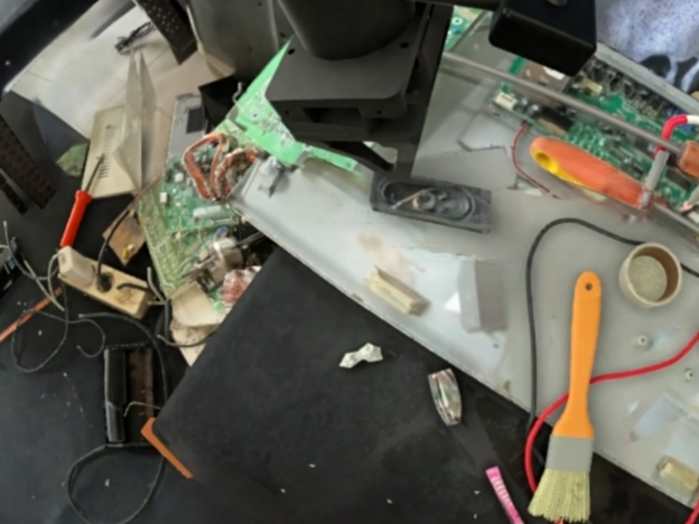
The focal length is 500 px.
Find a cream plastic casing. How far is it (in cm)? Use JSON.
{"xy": [122, 131], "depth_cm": 92.1}
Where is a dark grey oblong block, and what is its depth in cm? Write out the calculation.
Position in the image: (454, 211)
Edges: (370, 188), (491, 213)
Size in pixels = √((491 - 370)² + (213 - 188)²) = 124 px
Actual size ≈ 8.8 cm
Depth = focal length · actual size / size in pixels = 500 · 8.8 / 124 = 35.5 cm
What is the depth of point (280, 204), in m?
0.388
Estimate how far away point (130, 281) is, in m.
0.784
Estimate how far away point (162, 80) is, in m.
1.008
